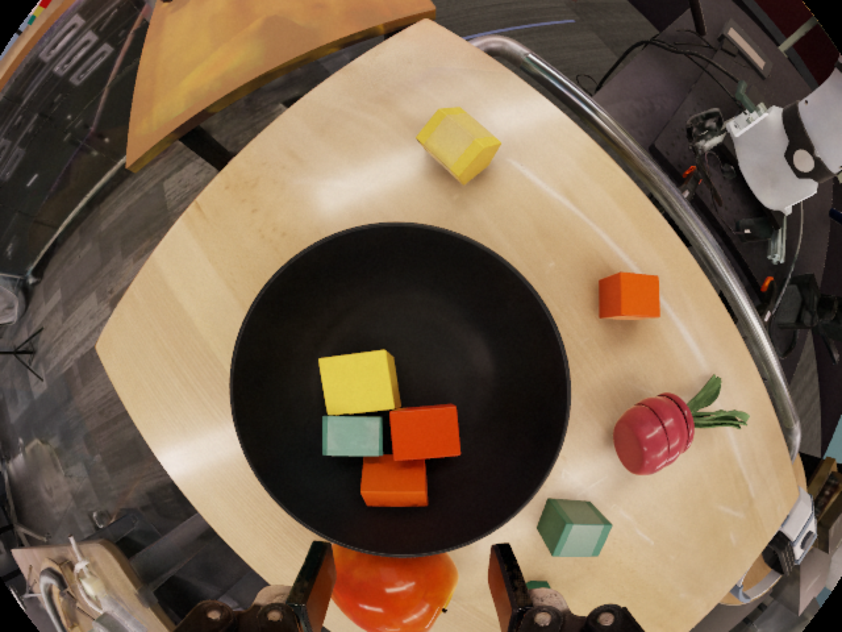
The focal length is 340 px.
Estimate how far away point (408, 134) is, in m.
0.227
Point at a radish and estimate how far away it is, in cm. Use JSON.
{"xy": [667, 419], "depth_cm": 16.6}
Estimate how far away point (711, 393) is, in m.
0.193
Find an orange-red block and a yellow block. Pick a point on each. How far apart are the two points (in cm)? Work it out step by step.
Orange-red block: pixel (417, 435), depth: about 17.3 cm
Yellow block: pixel (376, 381), depth: about 18.1 cm
Gap across the image: about 3.6 cm
Depth gap = 18.1 - 17.3 = 0.8 cm
Total distance = sqrt(gap across the image^2 + depth gap^2) = sqrt(3.6^2 + 0.8^2) = 3.7 cm
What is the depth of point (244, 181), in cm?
22.8
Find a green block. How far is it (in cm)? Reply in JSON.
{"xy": [557, 531], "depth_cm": 17.7}
